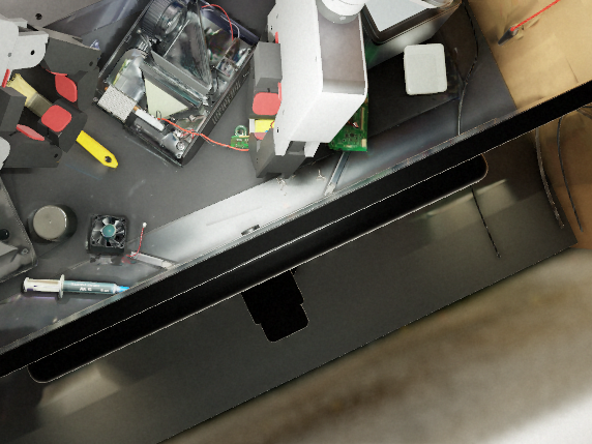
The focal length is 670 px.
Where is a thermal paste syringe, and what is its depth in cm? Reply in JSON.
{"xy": [37, 286], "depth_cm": 94.4}
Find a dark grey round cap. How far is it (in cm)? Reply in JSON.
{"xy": [49, 217], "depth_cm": 91.7}
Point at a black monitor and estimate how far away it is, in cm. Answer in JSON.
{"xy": [312, 226], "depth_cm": 46.0}
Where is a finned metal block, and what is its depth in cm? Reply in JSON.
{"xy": [117, 102], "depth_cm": 90.5}
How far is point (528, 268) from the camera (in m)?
1.02
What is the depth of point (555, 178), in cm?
96.9
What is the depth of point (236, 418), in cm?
94.6
